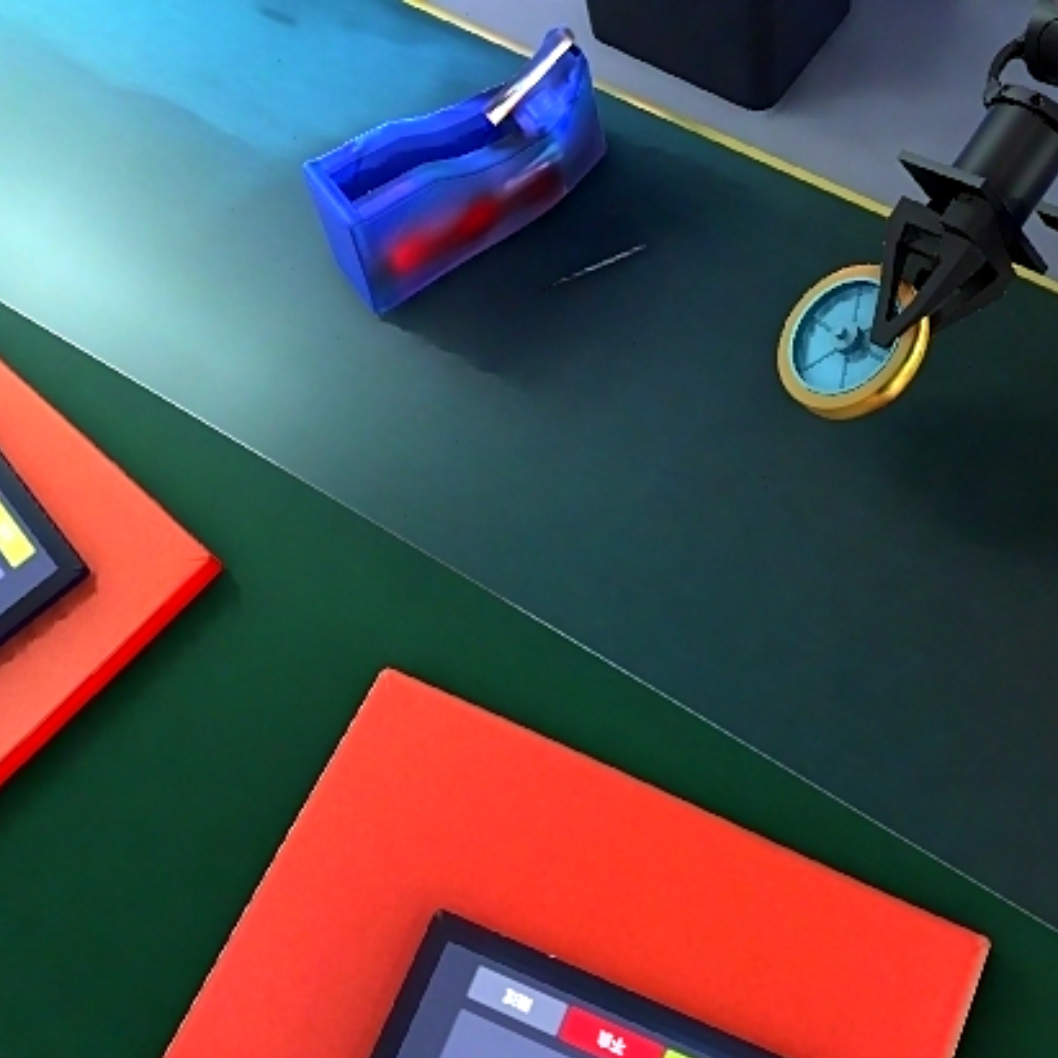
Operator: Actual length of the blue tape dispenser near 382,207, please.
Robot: About 0.220m.
